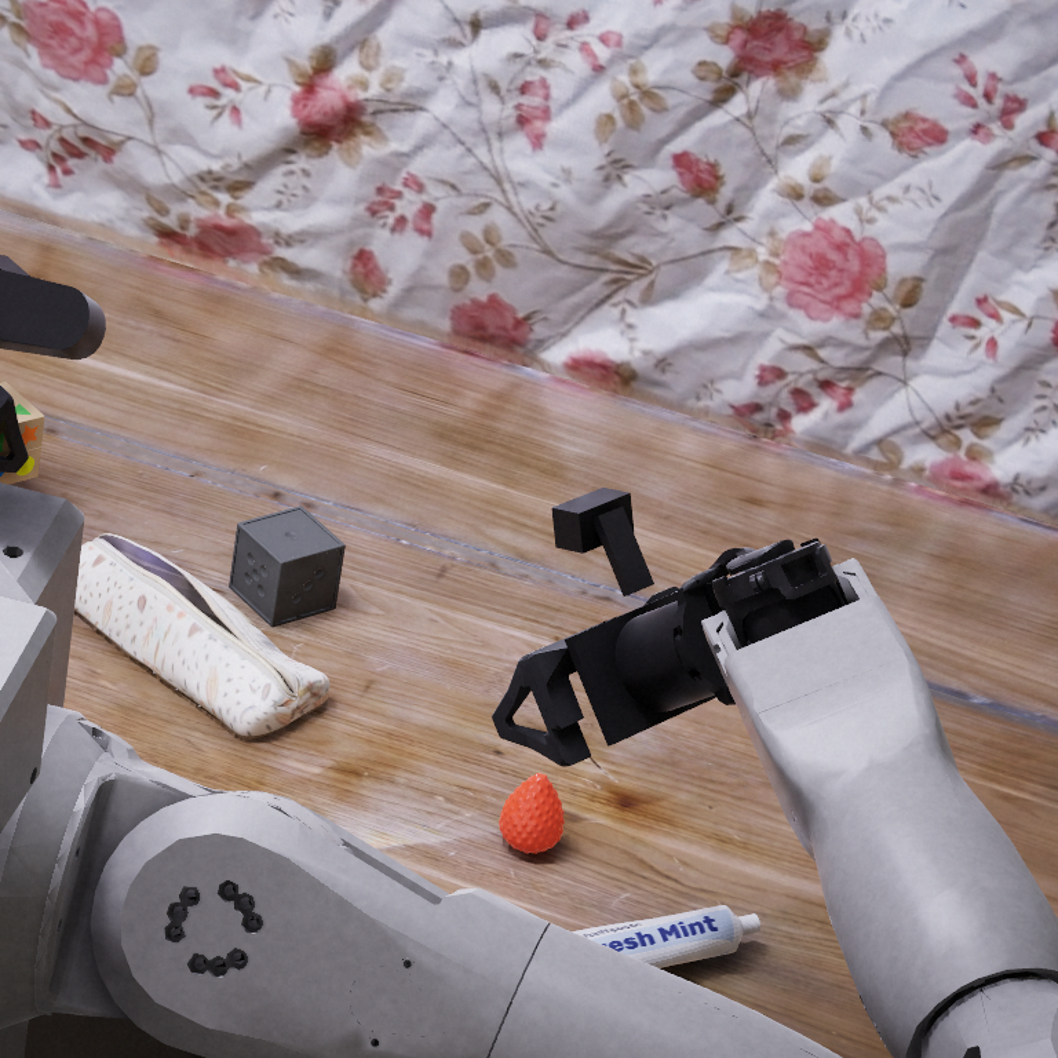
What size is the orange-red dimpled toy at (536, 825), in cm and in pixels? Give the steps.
Physical span ≈ 4.4 cm
Edge pixels: (515, 788), (549, 848)
Apparent span = √((549 − 515)² + (848 − 788)²) = 69 px
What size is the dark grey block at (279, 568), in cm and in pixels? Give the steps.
Physical span ≈ 8.6 cm
Edge pixels: (229, 582), (344, 550)
Apparent span = √((344 − 229)² + (582 − 550)²) = 119 px
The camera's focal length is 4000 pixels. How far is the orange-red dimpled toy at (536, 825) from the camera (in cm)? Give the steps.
Depth = focal length × physical span / apparent span = 4000 × 4.4 / 69 = 255.1 cm
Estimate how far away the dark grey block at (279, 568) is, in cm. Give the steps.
Depth = focal length × physical span / apparent span = 4000 × 8.6 / 119 = 289.1 cm
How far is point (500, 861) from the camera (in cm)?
252.4
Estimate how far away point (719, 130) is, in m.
2.900
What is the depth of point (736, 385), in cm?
300.1
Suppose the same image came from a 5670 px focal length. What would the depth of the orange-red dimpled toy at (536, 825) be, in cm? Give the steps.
Depth = focal length × physical span / apparent span = 5670 × 4.4 / 69 = 361.6 cm
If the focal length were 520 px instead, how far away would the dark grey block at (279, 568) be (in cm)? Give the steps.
Depth = focal length × physical span / apparent span = 520 × 8.6 / 119 = 37.6 cm
